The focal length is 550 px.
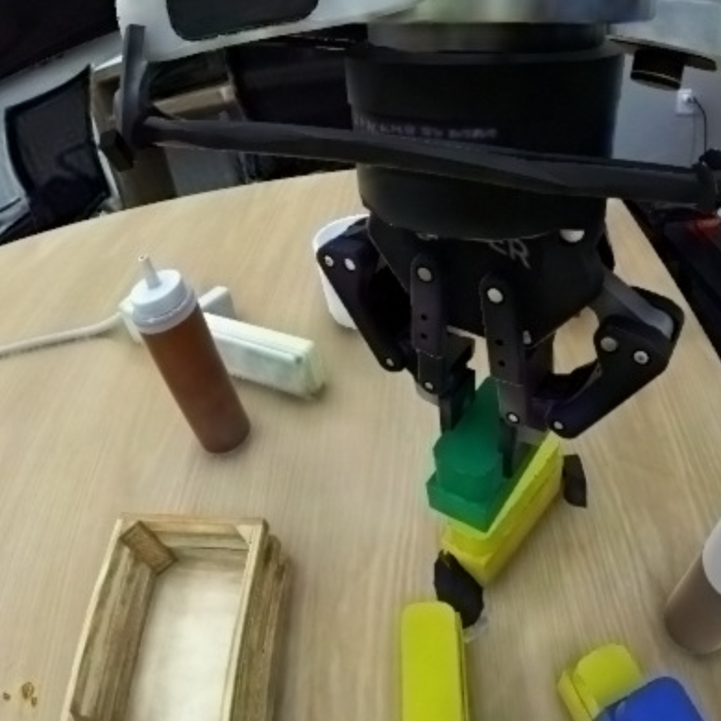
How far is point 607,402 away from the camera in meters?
0.160

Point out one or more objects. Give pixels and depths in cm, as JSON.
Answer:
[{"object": "chair", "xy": [41, 158], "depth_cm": 156.9}, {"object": "wooden basket", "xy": [180, 716], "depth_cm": 28.2}, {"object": "red brown sauce bottle", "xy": [178, 348], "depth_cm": 36.8}]

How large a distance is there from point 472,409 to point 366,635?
0.172 m

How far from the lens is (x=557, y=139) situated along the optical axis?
11.3cm

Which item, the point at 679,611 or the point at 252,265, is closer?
the point at 679,611

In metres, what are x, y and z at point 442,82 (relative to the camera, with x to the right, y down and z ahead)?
(0.015, -0.060, 0.106)

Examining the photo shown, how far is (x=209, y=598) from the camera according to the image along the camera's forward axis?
0.343 m

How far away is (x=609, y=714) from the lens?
7.19 inches

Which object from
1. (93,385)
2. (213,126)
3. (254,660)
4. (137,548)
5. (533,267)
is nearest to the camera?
(213,126)

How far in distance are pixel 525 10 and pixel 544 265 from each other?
3.05 inches

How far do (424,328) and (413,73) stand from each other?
96 mm

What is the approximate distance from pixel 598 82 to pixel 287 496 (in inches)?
13.98

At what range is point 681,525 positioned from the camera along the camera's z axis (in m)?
0.313

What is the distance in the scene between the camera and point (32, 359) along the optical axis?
0.619 metres

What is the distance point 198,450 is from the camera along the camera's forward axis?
45.3 cm

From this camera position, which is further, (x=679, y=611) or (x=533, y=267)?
(x=679, y=611)

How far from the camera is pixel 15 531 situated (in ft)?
1.382

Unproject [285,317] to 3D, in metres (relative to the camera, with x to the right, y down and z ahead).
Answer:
(-0.079, -0.045, 0.571)
